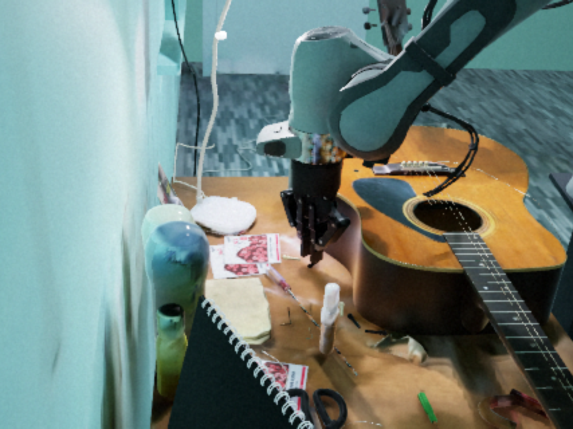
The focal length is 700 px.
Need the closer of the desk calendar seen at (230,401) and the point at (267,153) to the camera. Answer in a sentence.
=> Of the two, the desk calendar seen at (230,401) and the point at (267,153), the one nearest the camera is the desk calendar seen at (230,401).
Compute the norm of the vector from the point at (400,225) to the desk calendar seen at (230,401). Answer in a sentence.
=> The Euclidean distance from the point at (400,225) to the desk calendar seen at (230,401) measures 44.3 cm.
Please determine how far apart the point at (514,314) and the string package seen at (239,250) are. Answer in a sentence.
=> A straight line from the point at (514,314) to the string package seen at (239,250) would be 46.1 cm long.
